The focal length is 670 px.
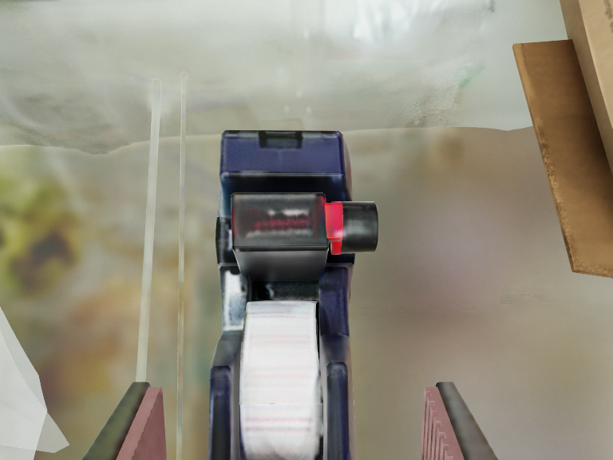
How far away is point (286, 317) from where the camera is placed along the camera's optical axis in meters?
0.20

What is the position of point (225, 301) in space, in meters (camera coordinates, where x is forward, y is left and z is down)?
(0.225, 0.027, 0.024)

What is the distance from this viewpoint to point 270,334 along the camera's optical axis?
0.19m

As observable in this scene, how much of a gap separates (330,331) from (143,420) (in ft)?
0.30

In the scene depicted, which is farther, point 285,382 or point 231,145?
point 231,145

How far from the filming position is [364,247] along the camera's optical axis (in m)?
0.20

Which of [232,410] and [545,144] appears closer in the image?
[232,410]

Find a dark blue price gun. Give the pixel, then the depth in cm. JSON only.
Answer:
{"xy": [286, 186], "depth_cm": 23.1}

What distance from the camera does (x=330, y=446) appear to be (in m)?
0.17

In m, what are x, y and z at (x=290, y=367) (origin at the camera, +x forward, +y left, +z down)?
(0.185, 0.004, 0.038)

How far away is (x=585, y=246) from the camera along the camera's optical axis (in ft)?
0.91

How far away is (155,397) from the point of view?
15.0 centimetres

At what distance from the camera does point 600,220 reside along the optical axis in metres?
0.28

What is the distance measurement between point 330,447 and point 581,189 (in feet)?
0.59

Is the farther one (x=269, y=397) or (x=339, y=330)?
(x=339, y=330)

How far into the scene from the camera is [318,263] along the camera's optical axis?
0.21m

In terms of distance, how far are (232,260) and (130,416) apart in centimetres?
10.5

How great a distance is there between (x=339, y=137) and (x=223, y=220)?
53mm
